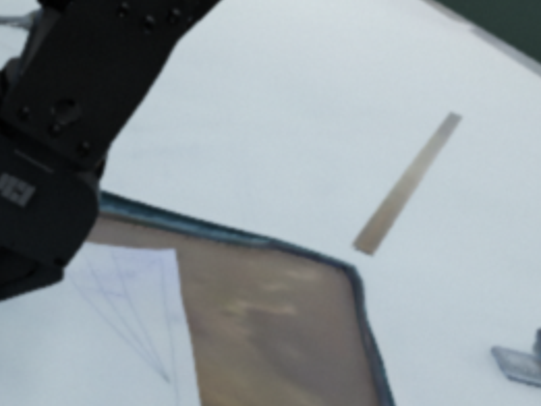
The camera sees the long wooden ruler located at column 374, row 235 at a depth of 0.95 m.
The camera sees pixel column 280, row 110 at a depth of 1.36 m.
The camera sees pixel column 394, row 342 at a depth of 0.72 m.
The camera sees pixel column 131, row 191 at a depth of 0.86 m.
The camera sees pixel column 67, row 220 at a depth of 0.40 m.
